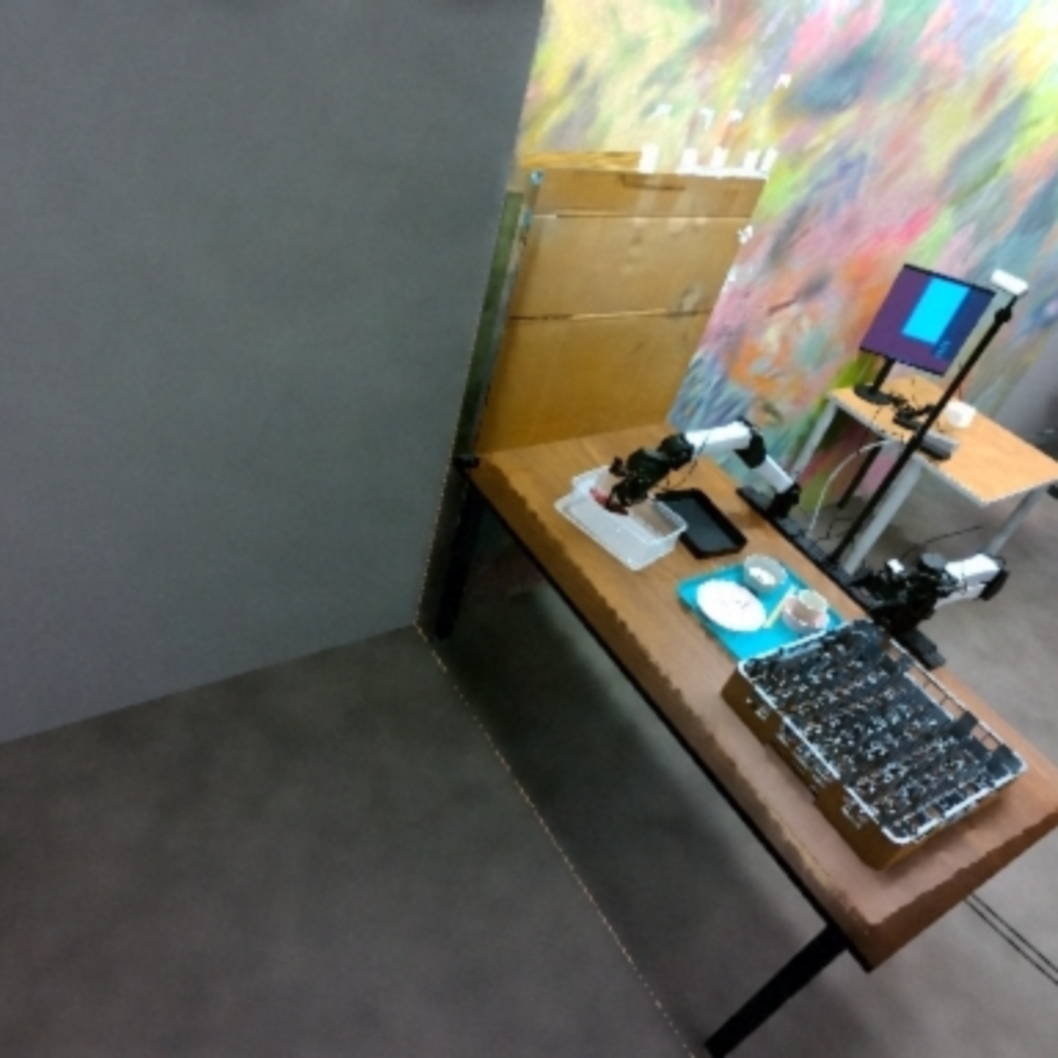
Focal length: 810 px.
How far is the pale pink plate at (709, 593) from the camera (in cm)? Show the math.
Real size ≈ 19.0 cm
Edges: (697, 590), (763, 623)
Apparent size = √((763 − 697)² + (623 − 590)²) = 74 px
Distance = focal length × real size ÷ apparent size = 810 × 19.0 ÷ 74 = 208.0 cm
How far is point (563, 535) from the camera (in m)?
2.28
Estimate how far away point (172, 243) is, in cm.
163.7
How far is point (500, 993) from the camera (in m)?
2.04
